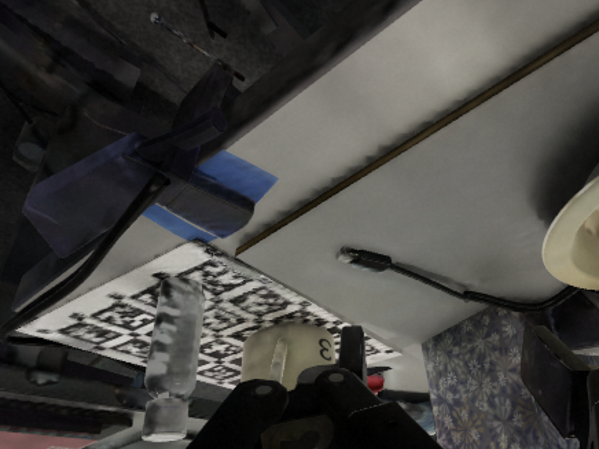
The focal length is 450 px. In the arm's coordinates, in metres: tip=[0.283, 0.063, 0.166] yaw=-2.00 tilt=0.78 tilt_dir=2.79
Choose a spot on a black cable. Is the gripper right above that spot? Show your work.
Black cable: at (366, 257)
Spot straight below the gripper: (402, 159)
Offset right in the picture ≈ -0.017 m
Offset up in the picture ≈ -0.080 m
Picture right, in the arm's axes = (cos(yaw), sin(yaw)) = (cos(-2.00), sin(-2.00)) = (-0.416, -0.909)
Picture up, in the arm's axes = (-sin(yaw), cos(yaw)) = (0.909, -0.416)
Move = offset right * picture right + offset up * picture up = -0.017 * (-0.416, -0.909) + (-0.080) * (0.909, -0.416) = (-0.066, 0.049) m
Goal = tip + move = (0.283, 0.063) + (-0.066, 0.049) = (0.217, 0.112) m
Length of the move = sqrt((-0.066)^2 + 0.049^2) = 0.082 m
Lined up (within 0.02 m)? 0.082 >= 0.02, so no
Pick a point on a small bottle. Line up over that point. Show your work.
Small bottle: at (172, 320)
Spot straight below the gripper: (402, 159)
Offset right in the picture ≈ -0.146 m
Offset up in the picture ≈ -0.111 m
Picture right, in the arm's axes = (cos(yaw), sin(yaw)) = (cos(-2.00), sin(-2.00)) = (-0.416, -0.909)
Picture up, in the arm's axes = (-sin(yaw), cos(yaw)) = (0.909, -0.416)
Move = offset right * picture right + offset up * picture up = -0.146 * (-0.416, -0.909) + (-0.111) * (0.909, -0.416) = (-0.040, 0.179) m
Goal = tip + move = (0.283, 0.063) + (-0.040, 0.179) = (0.243, 0.242) m
Length of the move = sqrt((-0.040)^2 + 0.179^2) = 0.183 m
Already lined up (within 0.02 m)? 0.183 >= 0.02, so no
